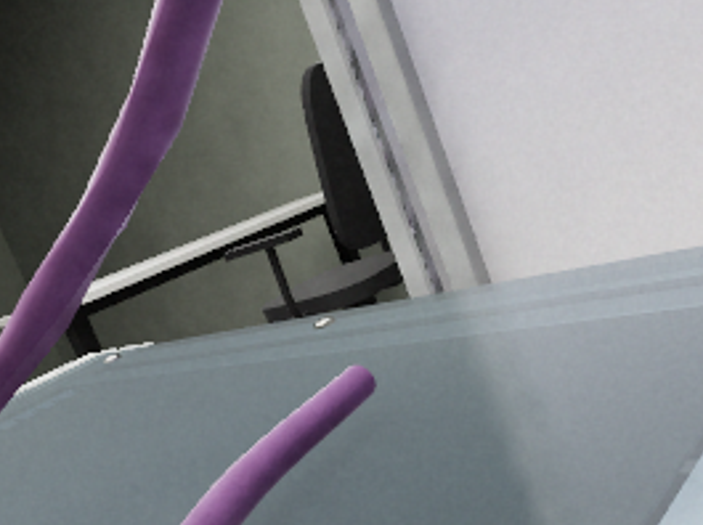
the point at column 489, row 271 camera depth = 32.2cm.
camera depth of the point at column 624, row 168 = 26.6cm.
camera depth of the point at column 518, row 266 = 31.1cm.
the point at column 468, row 250 camera range = 31.6cm.
depth to the point at column 324, row 396 = 18.3cm.
the point at column 494, row 67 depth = 28.7cm.
3D distance between the point at column 518, row 266 and the point at column 494, row 67 = 7.9cm.
